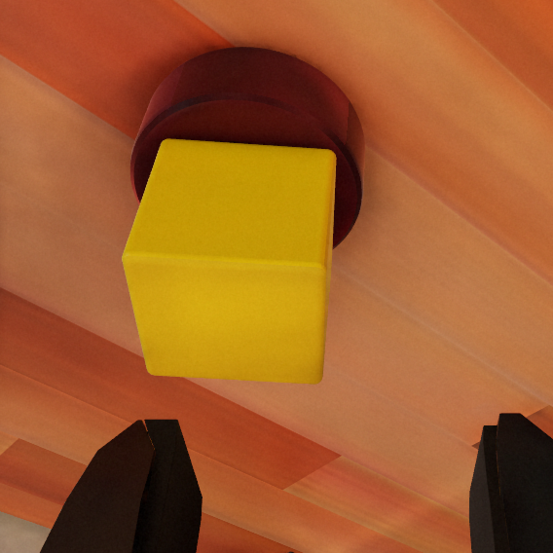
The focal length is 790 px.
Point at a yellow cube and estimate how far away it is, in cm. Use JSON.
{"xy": [243, 242], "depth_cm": 11.6}
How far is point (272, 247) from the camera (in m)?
0.116
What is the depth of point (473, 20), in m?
0.136
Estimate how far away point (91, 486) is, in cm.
10.6
